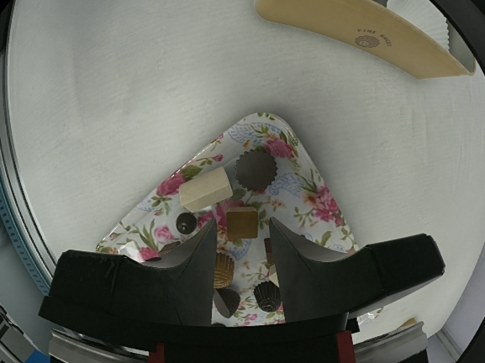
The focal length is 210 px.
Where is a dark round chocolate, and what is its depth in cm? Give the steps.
Location: (260, 176)
Endpoints: (240, 154), (270, 184)
Size in pixels = √((270 - 240)² + (184 - 154)²) = 42 px
Real size ≈ 2.9 cm
Depth = focal length · real size / size in pixels = 210 · 2.9 / 42 = 14.5 cm
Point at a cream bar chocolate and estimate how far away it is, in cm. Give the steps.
Location: (213, 192)
Endpoints: (180, 200), (228, 180)
Size in pixels = √((228 - 180)² + (200 - 180)²) = 52 px
Real size ≈ 3.5 cm
Depth = focal length · real size / size in pixels = 210 · 3.5 / 52 = 14.1 cm
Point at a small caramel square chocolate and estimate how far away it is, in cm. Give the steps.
Location: (245, 216)
Endpoints: (242, 207), (242, 238)
Size in pixels = 238 - 207 = 31 px
Real size ≈ 2.3 cm
Depth = focal length · real size / size in pixels = 210 · 2.3 / 31 = 15.6 cm
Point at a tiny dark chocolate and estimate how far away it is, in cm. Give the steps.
Location: (187, 219)
Endpoints: (186, 212), (186, 235)
Size in pixels = 235 - 212 = 23 px
Real size ≈ 1.7 cm
Depth = focal length · real size / size in pixels = 210 · 1.7 / 23 = 15.5 cm
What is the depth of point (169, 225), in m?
0.164
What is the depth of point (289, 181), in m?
0.157
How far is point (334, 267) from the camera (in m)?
0.047
